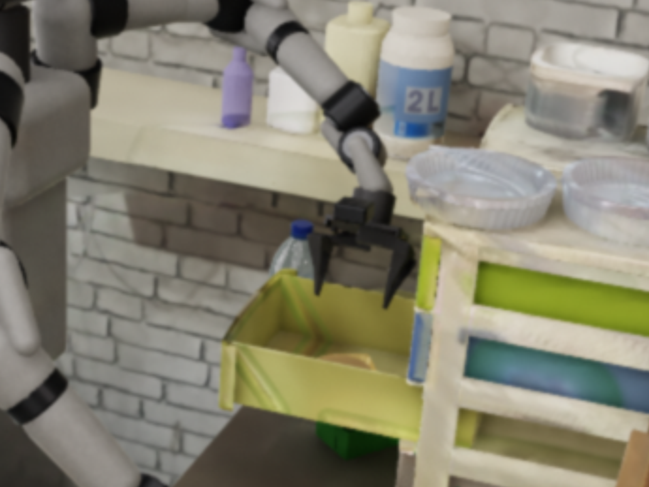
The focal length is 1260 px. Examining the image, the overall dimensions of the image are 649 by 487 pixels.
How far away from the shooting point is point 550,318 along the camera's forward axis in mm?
1427

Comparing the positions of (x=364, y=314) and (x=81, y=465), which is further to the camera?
(x=364, y=314)

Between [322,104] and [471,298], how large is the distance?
0.380 metres

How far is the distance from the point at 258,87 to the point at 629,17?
66.6 cm

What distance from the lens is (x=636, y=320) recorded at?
1.409 m

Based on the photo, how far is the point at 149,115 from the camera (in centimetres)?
213.0

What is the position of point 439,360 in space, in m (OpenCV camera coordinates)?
(0.134, 0.136, 1.477)

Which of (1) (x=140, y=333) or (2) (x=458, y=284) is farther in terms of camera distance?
(1) (x=140, y=333)

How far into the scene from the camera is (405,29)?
1.961 metres

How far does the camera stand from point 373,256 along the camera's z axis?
7.625ft

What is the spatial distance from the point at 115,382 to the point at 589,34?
121.2 centimetres

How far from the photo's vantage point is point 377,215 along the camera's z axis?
63.72 inches

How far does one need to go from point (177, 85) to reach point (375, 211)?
31.56 inches

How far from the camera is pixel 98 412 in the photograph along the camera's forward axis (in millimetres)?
2667

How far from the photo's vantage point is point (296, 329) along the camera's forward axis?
1.782 m

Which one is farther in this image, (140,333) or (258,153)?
(140,333)

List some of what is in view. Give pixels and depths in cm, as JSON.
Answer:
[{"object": "clear plastic bowl", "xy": [501, 183], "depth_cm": 152.0}]

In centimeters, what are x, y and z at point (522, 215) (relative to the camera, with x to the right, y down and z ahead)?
(22.1, -3.2, 140.8)
